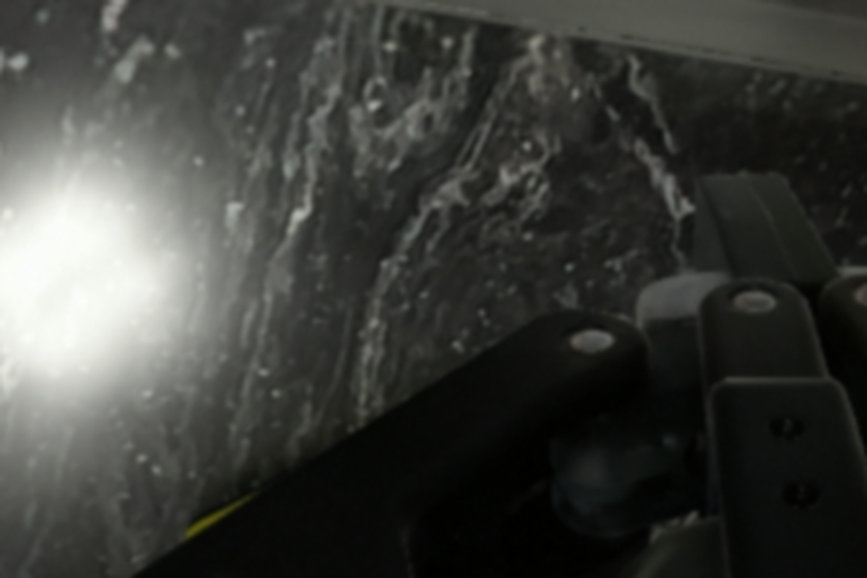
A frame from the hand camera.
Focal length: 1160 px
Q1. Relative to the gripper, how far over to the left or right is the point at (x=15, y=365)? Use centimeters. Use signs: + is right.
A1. -12.9

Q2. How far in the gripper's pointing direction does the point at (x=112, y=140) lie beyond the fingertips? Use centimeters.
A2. 5.5

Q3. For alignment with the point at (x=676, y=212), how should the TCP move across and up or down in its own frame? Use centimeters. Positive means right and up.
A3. 0.1, -2.4

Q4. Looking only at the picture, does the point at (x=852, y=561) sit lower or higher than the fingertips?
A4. lower

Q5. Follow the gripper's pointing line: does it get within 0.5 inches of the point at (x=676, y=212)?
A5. no

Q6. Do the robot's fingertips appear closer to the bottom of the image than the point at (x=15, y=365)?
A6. no

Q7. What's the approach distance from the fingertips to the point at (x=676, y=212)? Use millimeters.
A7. 63

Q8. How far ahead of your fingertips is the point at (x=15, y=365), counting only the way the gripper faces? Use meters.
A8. 0.047

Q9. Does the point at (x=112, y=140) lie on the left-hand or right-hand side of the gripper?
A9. left

